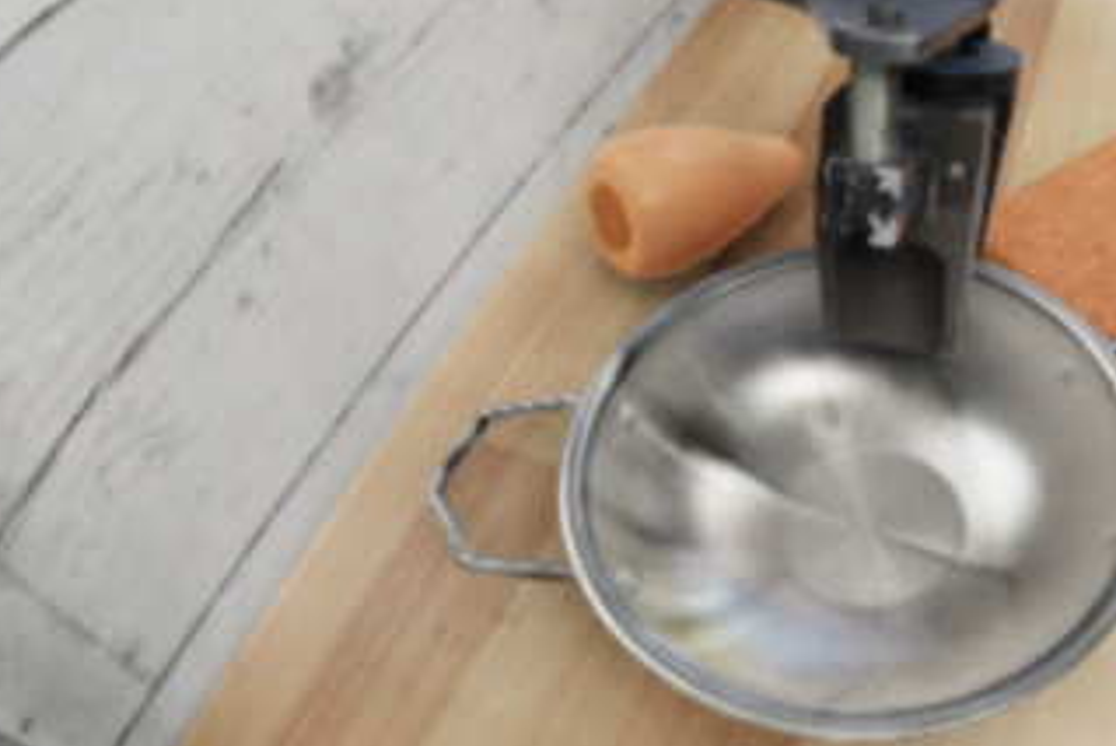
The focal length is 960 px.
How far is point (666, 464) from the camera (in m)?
0.18
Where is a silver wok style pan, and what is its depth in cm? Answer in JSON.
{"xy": [876, 590], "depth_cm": 16.2}
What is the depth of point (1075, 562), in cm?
14.6
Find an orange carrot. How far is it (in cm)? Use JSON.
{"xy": [697, 201], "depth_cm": 20.1}
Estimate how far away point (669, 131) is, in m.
0.21
